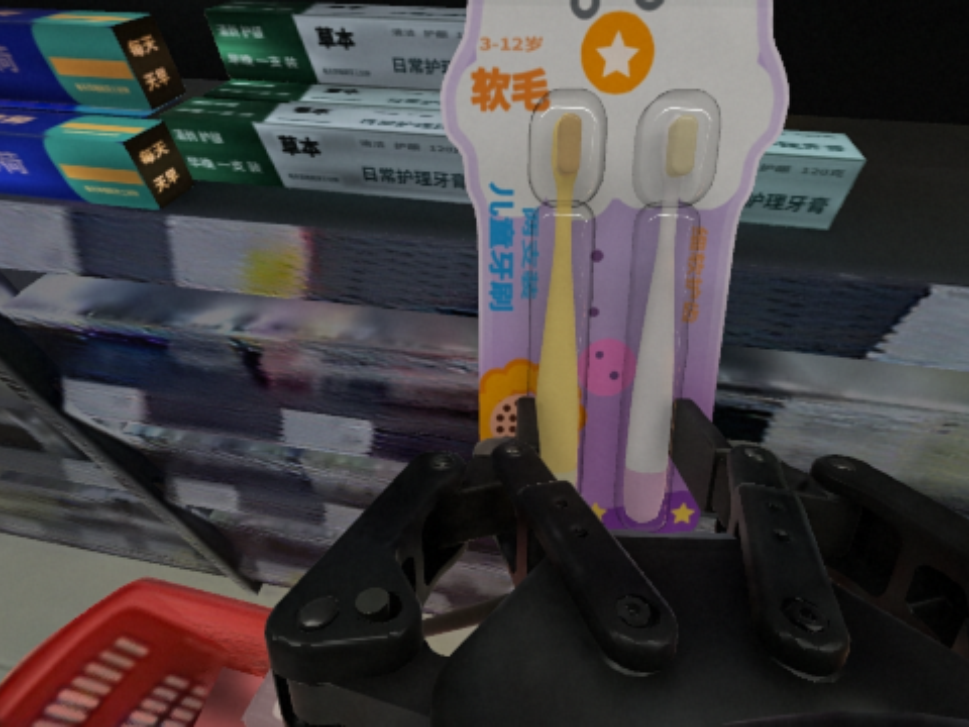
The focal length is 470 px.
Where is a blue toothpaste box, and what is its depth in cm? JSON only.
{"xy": [17, 162], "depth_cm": 32.0}
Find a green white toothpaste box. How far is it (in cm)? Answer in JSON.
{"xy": [382, 33], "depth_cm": 34.1}
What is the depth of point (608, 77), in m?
0.145
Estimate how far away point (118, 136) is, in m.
0.300
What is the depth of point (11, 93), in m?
0.344
